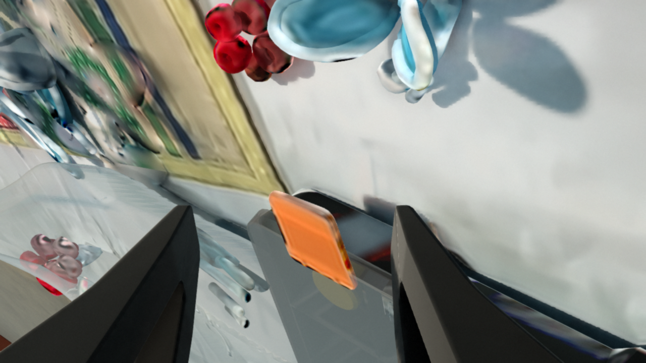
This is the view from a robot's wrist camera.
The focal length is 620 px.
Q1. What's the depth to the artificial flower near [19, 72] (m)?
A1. 0.420

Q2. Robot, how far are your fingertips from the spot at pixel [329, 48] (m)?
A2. 0.107

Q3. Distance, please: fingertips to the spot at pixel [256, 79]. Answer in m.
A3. 0.182

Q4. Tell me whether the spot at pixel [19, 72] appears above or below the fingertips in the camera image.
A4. above

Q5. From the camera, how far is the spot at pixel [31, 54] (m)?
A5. 0.421

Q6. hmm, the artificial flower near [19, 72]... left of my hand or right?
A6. left

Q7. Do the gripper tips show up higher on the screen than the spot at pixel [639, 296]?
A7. yes

